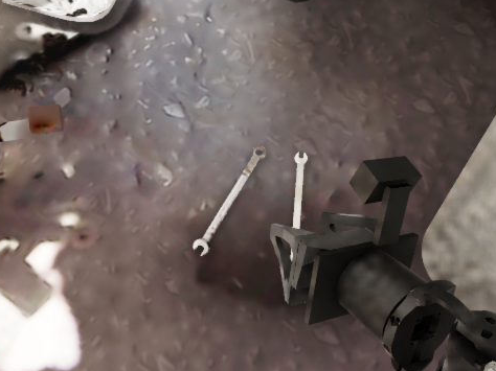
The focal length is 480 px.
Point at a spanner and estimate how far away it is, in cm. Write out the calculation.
Location: (227, 203)
Endpoints: (202, 245), (260, 146)
Span in pixels = √((260 - 202)² + (245 - 146)²) = 115 px
Physical span ≈ 14.6 cm
Distance = focal length × physical span / span in pixels = 480 × 14.6 / 115 = 60.9 cm
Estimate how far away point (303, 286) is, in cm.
40.4
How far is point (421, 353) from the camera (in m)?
0.356
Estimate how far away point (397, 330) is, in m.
0.330
